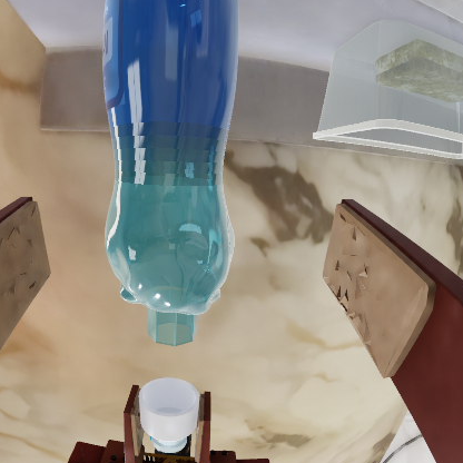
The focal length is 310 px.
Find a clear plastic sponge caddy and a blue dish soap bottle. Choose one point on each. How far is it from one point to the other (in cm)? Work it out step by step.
Clear plastic sponge caddy: pixel (447, 102), depth: about 13.7 cm
Blue dish soap bottle: pixel (190, 100), depth: about 10.0 cm
Gap in the image plane: about 15.6 cm
Depth gap = 13.7 - 10.0 = 3.7 cm
Total distance = sqrt(gap in the image plane^2 + depth gap^2) = sqrt(15.6^2 + 3.7^2) = 16.0 cm
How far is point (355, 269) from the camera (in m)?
0.062
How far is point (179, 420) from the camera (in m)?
0.123
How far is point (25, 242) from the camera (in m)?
0.066
